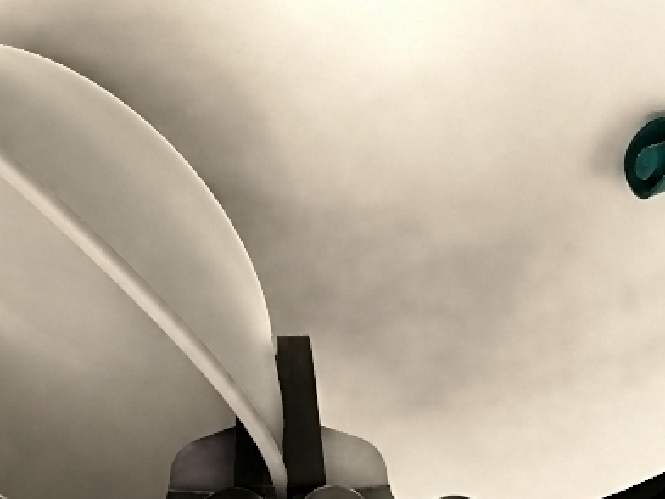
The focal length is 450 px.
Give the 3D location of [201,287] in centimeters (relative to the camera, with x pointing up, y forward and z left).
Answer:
(-0.5, 5.8, 1.7)

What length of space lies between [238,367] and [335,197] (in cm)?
8.4

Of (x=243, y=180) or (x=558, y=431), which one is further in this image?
(x=558, y=431)

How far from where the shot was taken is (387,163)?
0.13m

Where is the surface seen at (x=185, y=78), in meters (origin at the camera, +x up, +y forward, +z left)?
(0.049, 0.117, 0.041)

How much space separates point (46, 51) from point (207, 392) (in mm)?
124

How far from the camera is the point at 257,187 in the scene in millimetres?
137

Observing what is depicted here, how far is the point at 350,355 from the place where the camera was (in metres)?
0.18

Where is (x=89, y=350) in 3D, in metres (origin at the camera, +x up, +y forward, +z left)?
(-0.042, 0.156, 0.093)

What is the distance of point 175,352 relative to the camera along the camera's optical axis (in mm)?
147

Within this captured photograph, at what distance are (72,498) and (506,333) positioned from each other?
0.581 ft

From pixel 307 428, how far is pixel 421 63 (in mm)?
92

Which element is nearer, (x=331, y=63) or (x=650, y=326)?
(x=331, y=63)

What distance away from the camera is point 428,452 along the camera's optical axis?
22.3 cm

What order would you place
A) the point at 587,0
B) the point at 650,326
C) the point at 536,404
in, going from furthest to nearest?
the point at 536,404
the point at 650,326
the point at 587,0

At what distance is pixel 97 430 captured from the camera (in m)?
0.15

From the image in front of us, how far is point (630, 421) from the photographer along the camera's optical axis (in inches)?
8.13

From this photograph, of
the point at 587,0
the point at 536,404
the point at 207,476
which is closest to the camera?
the point at 207,476

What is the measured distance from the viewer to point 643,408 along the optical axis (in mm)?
199

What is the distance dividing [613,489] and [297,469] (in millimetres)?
320

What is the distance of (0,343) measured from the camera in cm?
14.8

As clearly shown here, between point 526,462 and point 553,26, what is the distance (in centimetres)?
22.8

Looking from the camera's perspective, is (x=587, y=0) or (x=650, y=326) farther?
(x=650, y=326)
